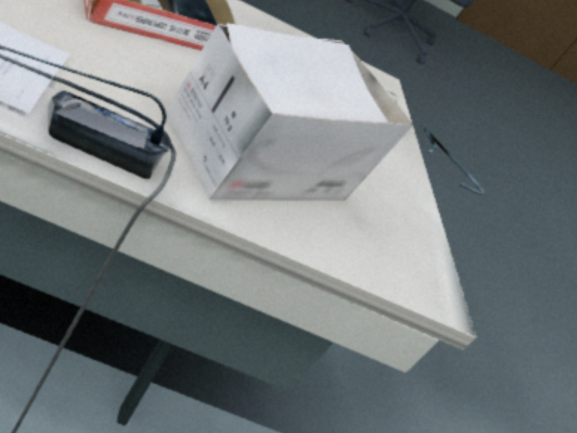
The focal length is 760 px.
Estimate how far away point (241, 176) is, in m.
1.301
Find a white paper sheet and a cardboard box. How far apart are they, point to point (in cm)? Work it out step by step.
White paper sheet: at (17, 78), depth ≈ 130.9 cm
Cardboard box: at (308, 164), depth ≈ 135.4 cm
Offset across the image ≈ 52.9 cm
Depth offset = 135.4 - 130.9 = 4.5 cm
Straight-line distance = √(offset across the image² + depth offset²) = √(52.9² + 4.5²) = 53.1 cm
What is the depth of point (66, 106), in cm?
125.4
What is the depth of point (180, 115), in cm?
140.0
